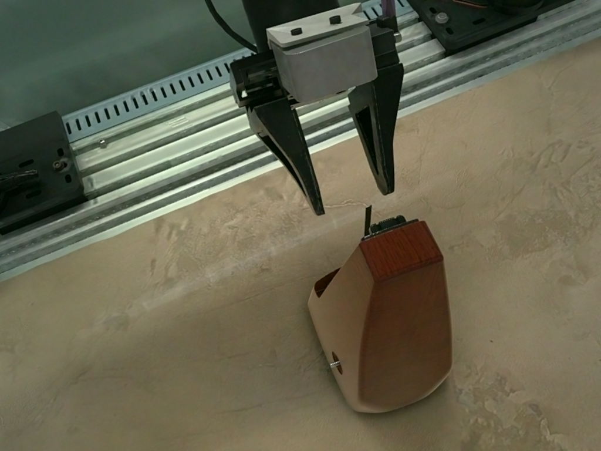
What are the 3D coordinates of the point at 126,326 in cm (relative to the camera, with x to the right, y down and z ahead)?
(-15.5, 9.0, 47.5)

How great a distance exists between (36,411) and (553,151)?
52.7 cm

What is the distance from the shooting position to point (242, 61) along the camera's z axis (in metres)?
0.299

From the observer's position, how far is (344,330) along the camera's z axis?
0.355m

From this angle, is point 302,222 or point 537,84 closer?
point 302,222

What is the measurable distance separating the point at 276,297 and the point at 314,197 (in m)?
0.172

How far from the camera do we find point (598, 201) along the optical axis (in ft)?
1.622

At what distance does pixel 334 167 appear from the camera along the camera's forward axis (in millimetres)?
531

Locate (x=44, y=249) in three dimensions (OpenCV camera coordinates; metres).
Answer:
(-0.261, 0.025, 0.542)

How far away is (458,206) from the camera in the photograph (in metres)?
0.503

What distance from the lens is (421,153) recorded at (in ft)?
1.743

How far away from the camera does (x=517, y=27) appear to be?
0.601 m

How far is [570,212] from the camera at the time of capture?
491 millimetres

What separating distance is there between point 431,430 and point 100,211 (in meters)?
0.383

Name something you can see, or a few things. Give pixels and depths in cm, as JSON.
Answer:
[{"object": "brown wooden metronome", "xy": [367, 311], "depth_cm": 29.7}]

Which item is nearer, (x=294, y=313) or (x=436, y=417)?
(x=436, y=417)

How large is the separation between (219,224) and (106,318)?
0.435ft
